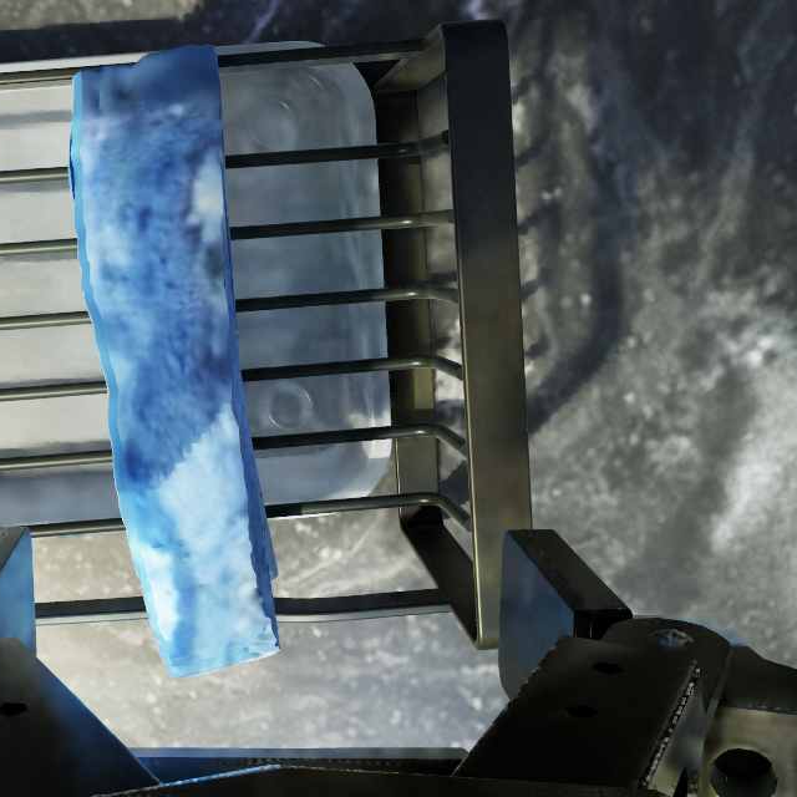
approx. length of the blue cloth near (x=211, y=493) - 10.3 cm
